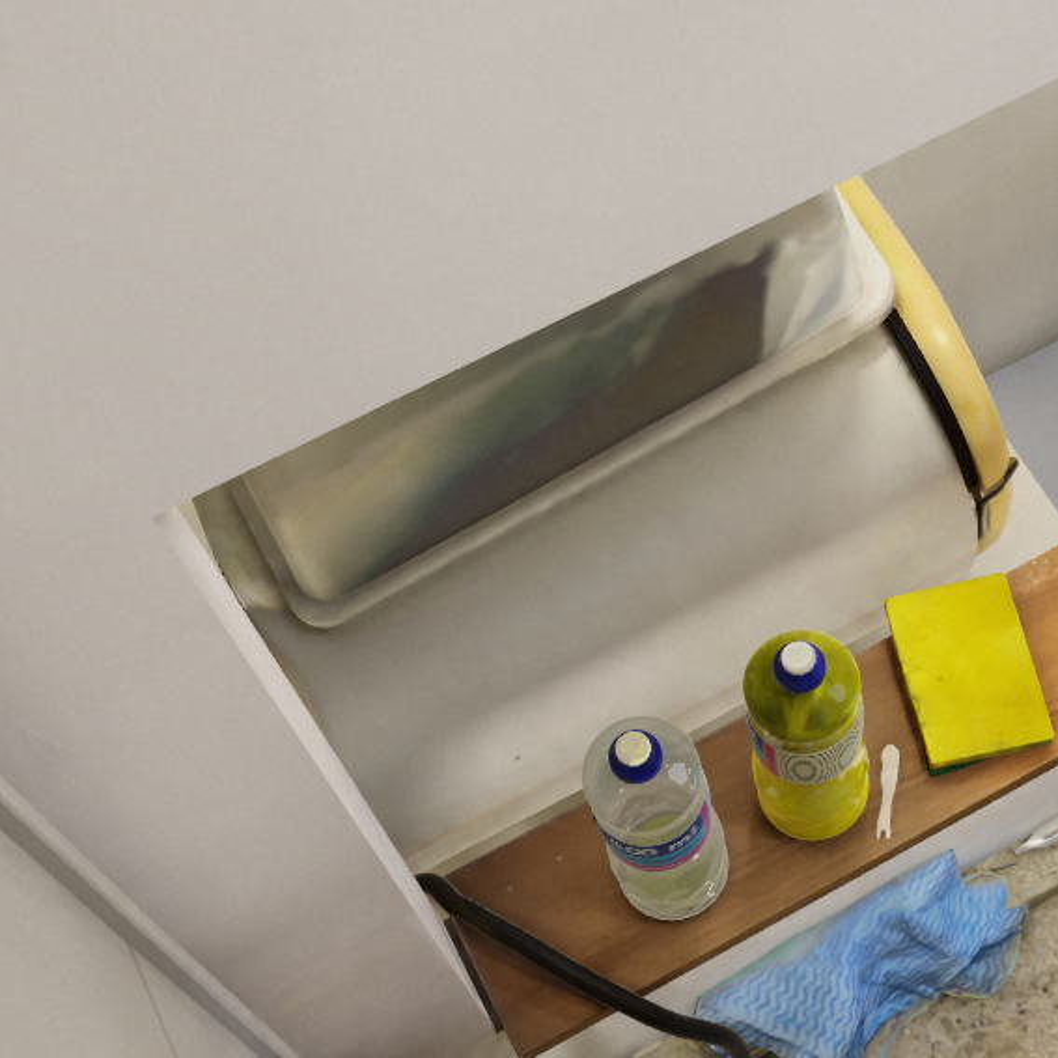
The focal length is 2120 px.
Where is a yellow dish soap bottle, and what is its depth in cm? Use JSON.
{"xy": [827, 773], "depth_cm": 112.7}
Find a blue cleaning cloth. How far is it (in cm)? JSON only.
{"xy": [892, 937], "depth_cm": 137.8}
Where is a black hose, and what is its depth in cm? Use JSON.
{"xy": [577, 978], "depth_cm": 118.3}
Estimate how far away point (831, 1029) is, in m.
1.353
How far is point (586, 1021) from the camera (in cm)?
120.2
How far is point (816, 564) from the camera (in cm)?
126.4
